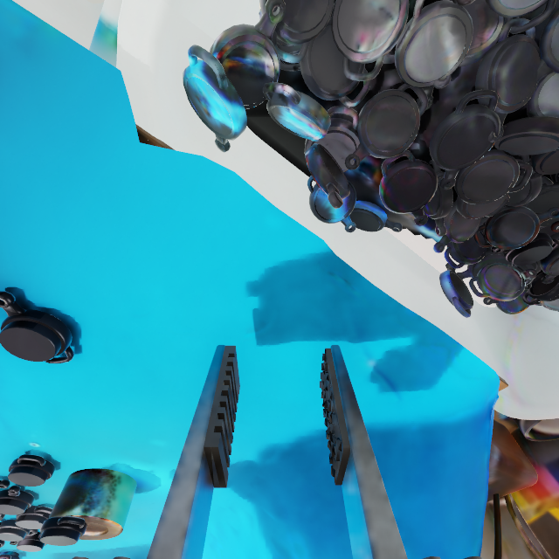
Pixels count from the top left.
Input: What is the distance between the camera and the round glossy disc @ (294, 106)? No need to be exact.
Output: Approx. 4 inches
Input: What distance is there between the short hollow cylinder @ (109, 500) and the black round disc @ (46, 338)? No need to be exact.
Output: Approx. 6 inches
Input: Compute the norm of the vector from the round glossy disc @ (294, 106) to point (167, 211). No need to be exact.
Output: Approx. 2 inches
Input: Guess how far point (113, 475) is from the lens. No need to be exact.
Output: Approx. 8 inches
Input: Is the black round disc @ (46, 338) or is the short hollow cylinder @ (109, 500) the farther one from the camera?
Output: The short hollow cylinder
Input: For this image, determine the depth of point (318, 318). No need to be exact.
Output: Approx. 5 inches
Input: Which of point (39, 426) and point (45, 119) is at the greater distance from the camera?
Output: Point (39, 426)
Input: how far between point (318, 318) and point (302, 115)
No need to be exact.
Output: Approx. 3 inches
